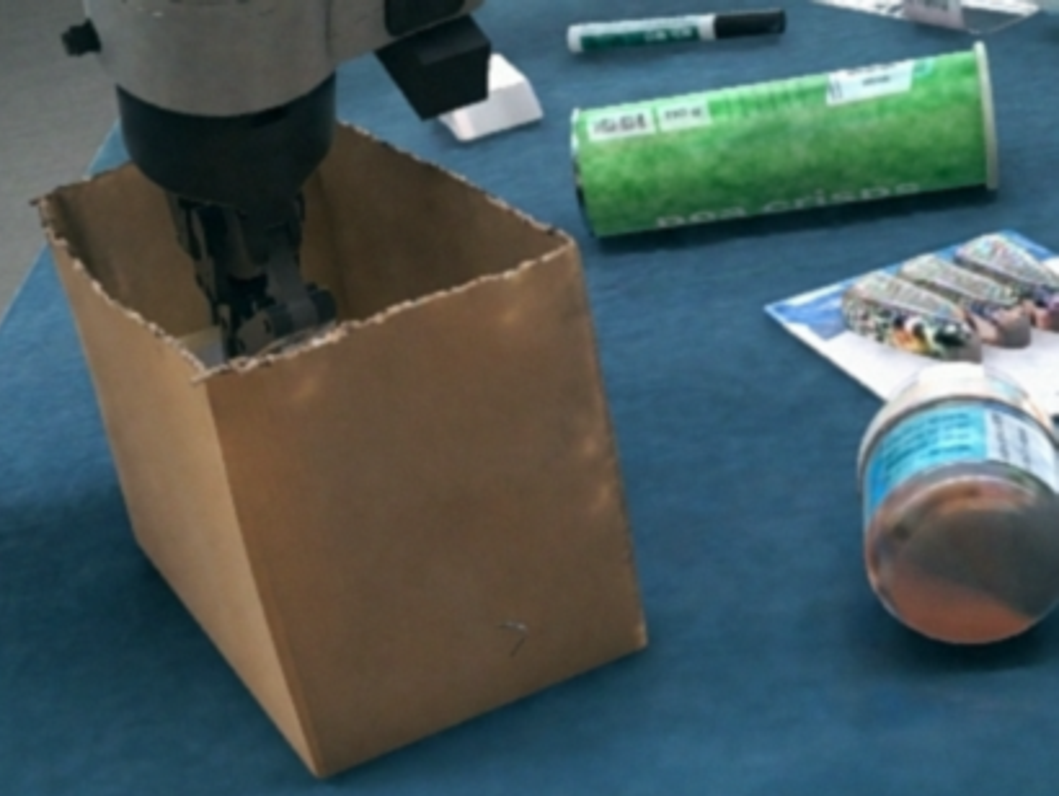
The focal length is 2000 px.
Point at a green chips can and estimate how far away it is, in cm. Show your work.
Pixel: (652, 174)
Opposite edges: (573, 176), (984, 116)
Apparent span = √((984 - 573)² + (176 - 116)²) = 415 px
Actual span ≈ 19.7 cm
Depth = focal length · actual span / apparent span = 2000 · 19.7 / 415 = 94.9 cm
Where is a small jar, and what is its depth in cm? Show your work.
Pixel: (990, 538)
Opposite edges: (960, 401), (960, 643)
Apparent span = 643 - 401 = 242 px
Actual span ≈ 8.0 cm
Depth = focal length · actual span / apparent span = 2000 · 8.0 / 242 = 66.1 cm
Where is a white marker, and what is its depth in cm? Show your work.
Pixel: (621, 37)
Opposite edges: (568, 39), (712, 27)
Apparent span = √((712 - 568)² + (39 - 27)²) = 144 px
Actual span ≈ 9.7 cm
Depth = focal length · actual span / apparent span = 2000 · 9.7 / 144 = 134.7 cm
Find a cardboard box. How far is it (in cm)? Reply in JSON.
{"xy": [455, 357], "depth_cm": 62.8}
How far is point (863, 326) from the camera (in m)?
0.865
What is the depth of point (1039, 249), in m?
0.906
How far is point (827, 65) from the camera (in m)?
1.199
